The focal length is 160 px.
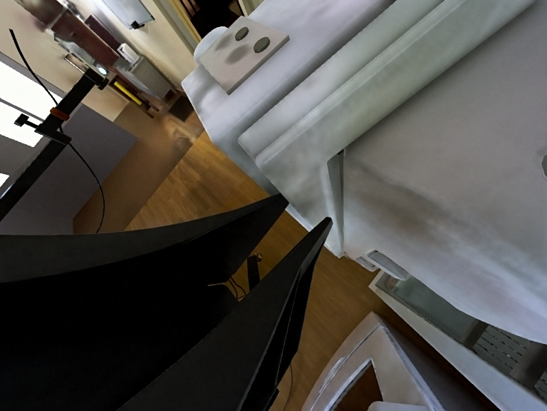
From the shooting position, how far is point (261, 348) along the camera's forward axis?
43 mm

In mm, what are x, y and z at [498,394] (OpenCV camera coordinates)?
(212, 177, 149)

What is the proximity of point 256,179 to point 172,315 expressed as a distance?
7.7 centimetres

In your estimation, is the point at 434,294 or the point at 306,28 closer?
the point at 306,28

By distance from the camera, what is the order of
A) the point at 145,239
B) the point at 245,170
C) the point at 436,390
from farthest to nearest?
the point at 436,390, the point at 245,170, the point at 145,239

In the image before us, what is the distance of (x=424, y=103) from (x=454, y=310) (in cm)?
84.0

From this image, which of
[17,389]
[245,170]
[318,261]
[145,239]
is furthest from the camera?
[318,261]

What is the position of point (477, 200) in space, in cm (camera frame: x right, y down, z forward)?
(6.7, -0.2, 5.2)

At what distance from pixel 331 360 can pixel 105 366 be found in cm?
110.1

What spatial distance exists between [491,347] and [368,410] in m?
0.55

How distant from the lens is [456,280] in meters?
0.09

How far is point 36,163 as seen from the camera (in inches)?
15.48

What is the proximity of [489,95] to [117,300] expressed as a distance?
0.530 feet

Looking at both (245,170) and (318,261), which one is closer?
(245,170)

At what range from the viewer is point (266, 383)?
64 mm

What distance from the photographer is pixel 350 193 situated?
10.6 centimetres

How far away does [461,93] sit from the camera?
0.06 metres

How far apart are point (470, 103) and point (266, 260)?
4.247 ft

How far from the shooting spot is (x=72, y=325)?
48 mm

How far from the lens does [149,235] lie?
0.218 feet

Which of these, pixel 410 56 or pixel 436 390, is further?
pixel 436 390

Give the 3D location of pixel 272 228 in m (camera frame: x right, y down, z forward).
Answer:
(-0.009, 0.195, 1.334)

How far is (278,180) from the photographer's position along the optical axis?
6.8cm
